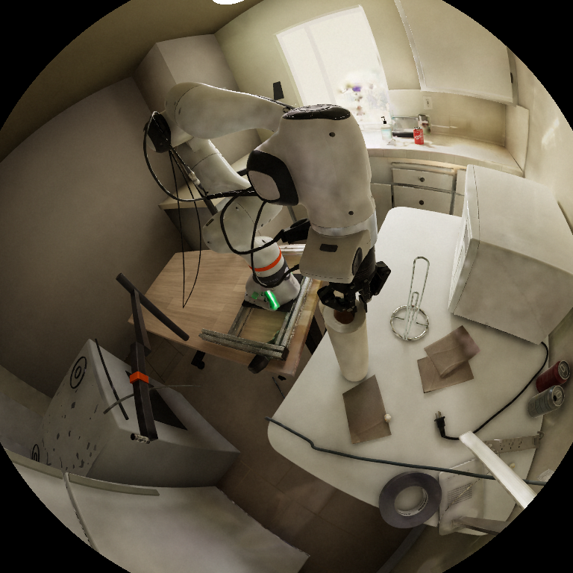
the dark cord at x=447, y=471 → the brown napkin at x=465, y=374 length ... 28.7 cm
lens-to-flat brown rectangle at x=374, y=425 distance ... 47.8 cm
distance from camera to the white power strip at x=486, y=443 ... 29.4 cm
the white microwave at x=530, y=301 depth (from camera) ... 33.4 cm
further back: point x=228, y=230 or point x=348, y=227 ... point x=228, y=230
